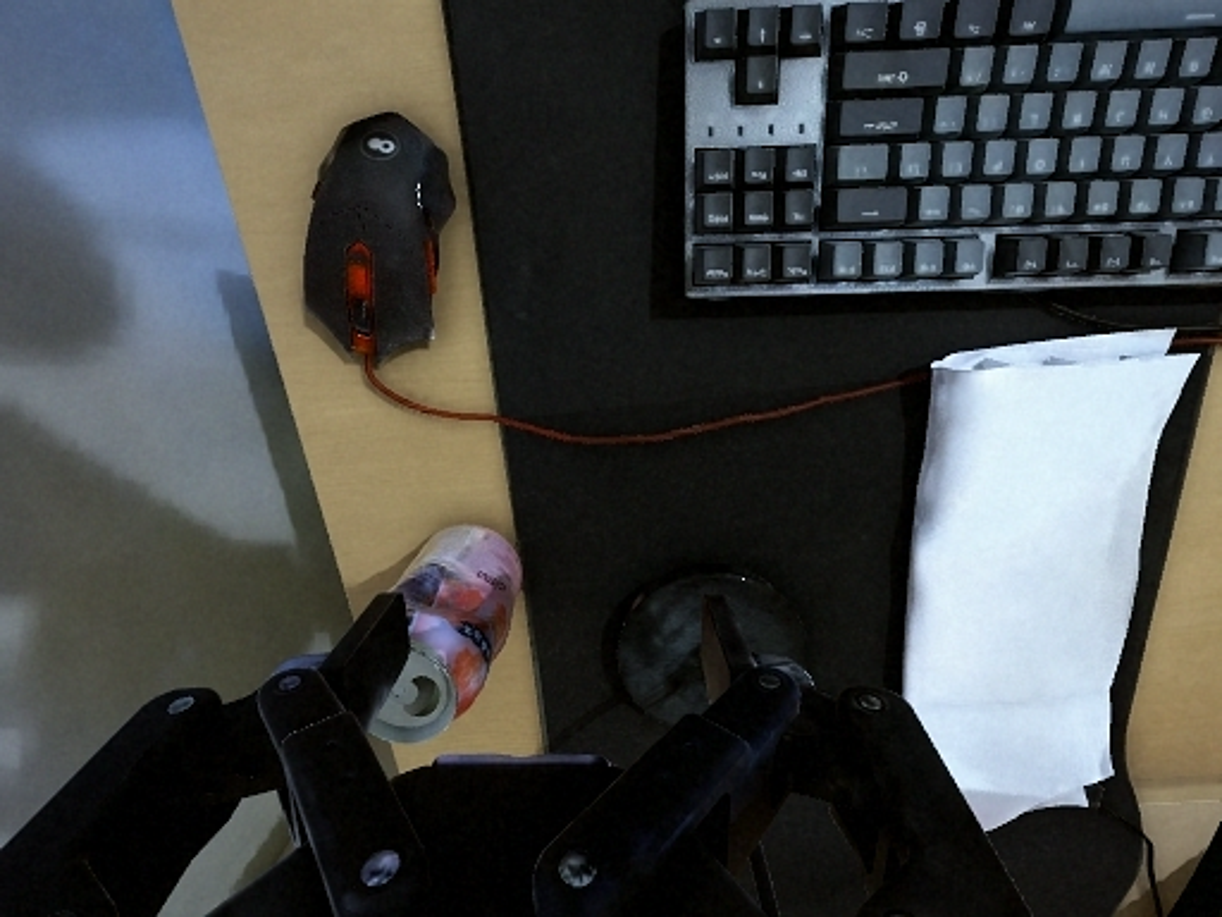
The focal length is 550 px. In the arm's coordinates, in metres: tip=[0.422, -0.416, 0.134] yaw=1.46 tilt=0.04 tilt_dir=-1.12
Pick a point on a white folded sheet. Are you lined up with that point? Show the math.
White folded sheet: pixel (1010, 423)
Going straight down, the gripper lands at: (592, 452)
Gap right in the picture ≈ 0.224 m
Gap up in the picture ≈ 0.027 m
Picture right, in the arm's axes = (cos(yaw), sin(yaw)) = (cos(1.46), sin(1.46)) = (0.111, 0.994)
Picture up, in the arm's axes = (-sin(yaw), cos(yaw)) = (-0.994, 0.111)
Move = gap right · picture right + gap up · picture up = 0.224 · (0.111, 0.994) + 0.027 · (-0.994, 0.111) = (-0.002, 0.226) m
Target = tip + move = (0.422, -0.416) + (-0.002, 0.226) = (0.420, -0.190) m
Length of the move = √((-0.002)² + 0.226²) = 0.226 m
Lined up (within 0.02 m)? 0.226 ≥ 0.02, so no
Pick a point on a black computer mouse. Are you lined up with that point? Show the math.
Black computer mouse: pixel (390, 282)
Going straight down, the gripper lands at: (592, 452)
Gap right in the picture ≈ -0.100 m
Gap up in the picture ≈ 0.097 m
Picture right, in the arm's axes = (cos(yaw), sin(yaw)) = (cos(1.46), sin(1.46)) = (0.111, 0.994)
Picture up, in the arm's axes = (-sin(yaw), cos(yaw)) = (-0.994, 0.111)
Move = gap right · picture right + gap up · picture up = -0.100 · (0.111, 0.994) + 0.097 · (-0.994, 0.111) = (-0.108, -0.089) m
Target = tip + move = (0.422, -0.416) + (-0.108, -0.089) = (0.314, -0.505) m
Length of the move = √((-0.108)² + (-0.089)²) = 0.140 m
Lined up (within 0.02 m)? 0.140 ≥ 0.02, so no
